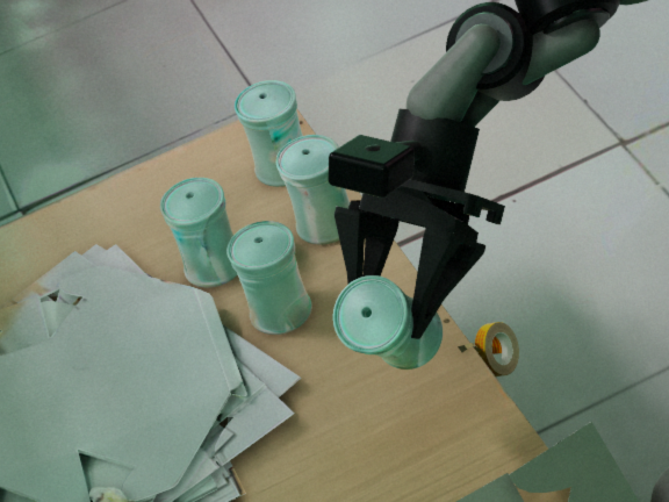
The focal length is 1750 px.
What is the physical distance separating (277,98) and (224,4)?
79.5cm

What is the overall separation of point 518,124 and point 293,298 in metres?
0.67

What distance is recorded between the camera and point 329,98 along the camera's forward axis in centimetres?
205.3

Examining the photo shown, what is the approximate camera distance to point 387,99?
6.665ft

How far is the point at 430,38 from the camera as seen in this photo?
2095 millimetres

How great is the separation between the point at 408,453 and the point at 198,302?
8.90 inches

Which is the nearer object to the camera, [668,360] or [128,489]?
[128,489]

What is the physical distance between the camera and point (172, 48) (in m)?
2.18

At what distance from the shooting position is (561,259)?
1799 mm

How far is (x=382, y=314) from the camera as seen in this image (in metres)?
1.15

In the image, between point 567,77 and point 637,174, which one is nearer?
point 637,174

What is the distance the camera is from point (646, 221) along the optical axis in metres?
1.81

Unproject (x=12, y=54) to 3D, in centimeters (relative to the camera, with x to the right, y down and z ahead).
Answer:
(-41.0, -25.1, 223.7)

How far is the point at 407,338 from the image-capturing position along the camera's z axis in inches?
45.76

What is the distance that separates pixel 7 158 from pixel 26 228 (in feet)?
1.92

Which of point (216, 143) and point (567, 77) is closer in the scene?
point (216, 143)

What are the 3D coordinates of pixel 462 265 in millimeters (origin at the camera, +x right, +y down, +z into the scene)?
(87, 10, 1183)
